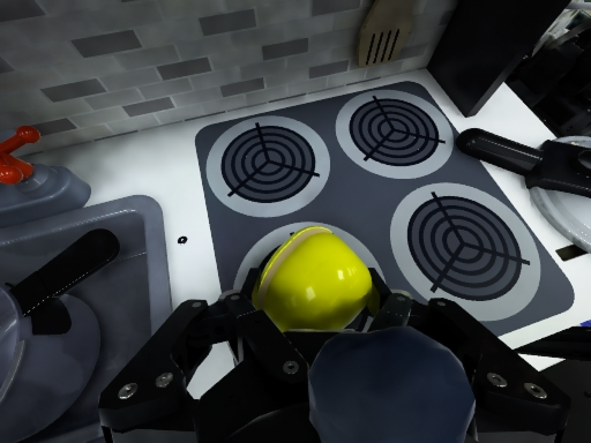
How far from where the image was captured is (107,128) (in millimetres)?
242

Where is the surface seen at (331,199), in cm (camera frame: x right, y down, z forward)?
(3.3, -2.0, 22.1)

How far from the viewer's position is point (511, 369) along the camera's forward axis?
0.271ft

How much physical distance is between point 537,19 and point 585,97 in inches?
7.86

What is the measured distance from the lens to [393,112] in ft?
0.86

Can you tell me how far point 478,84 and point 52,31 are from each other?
34.8 cm

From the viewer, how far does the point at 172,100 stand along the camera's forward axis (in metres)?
0.24

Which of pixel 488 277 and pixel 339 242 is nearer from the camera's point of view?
pixel 339 242

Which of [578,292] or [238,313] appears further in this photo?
[578,292]

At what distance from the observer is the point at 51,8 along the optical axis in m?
0.16

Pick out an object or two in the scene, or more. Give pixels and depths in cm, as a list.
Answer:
- wooden utensil (376, 31): 22.2 cm

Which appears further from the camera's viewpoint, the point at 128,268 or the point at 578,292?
the point at 128,268

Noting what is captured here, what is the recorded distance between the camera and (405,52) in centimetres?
26.5

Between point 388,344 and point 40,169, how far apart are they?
270 millimetres

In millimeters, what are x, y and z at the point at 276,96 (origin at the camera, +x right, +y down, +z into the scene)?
(-20, -135, 266)

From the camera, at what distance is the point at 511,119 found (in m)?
0.26

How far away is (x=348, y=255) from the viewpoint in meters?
0.14

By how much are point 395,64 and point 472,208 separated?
0.18 metres
